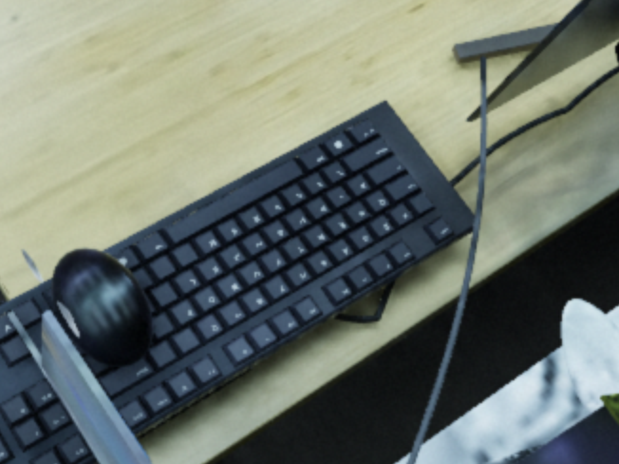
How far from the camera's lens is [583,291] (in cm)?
181.9

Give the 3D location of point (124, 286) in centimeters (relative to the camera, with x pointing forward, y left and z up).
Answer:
(85.1, 12.8, -3.7)

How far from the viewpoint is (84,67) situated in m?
1.036

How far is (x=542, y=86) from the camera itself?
107.0cm

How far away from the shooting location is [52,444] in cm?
83.4

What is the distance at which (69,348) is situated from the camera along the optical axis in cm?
63.6

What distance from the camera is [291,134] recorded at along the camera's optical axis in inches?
40.42

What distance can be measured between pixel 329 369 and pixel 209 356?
11.5 centimetres

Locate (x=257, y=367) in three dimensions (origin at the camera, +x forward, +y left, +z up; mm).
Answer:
(938, 39, -104)

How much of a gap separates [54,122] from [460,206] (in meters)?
0.345

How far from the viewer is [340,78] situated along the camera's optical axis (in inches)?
41.51

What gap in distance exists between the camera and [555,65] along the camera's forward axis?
36.75 inches

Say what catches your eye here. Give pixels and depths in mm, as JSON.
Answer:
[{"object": "black keyboard", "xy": [226, 261], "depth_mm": 895}, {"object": "mouse", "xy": [93, 280], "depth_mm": 847}]

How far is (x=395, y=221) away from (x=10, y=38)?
14.83 inches
